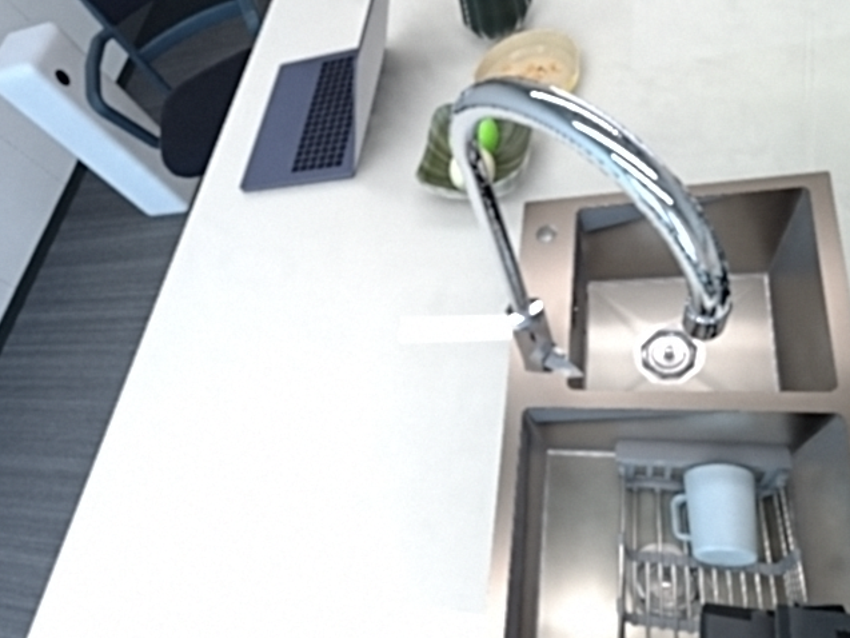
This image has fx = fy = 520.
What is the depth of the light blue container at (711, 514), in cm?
69.2
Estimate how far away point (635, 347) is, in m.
0.887
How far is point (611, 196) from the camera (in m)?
0.771
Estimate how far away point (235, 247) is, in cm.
96.5
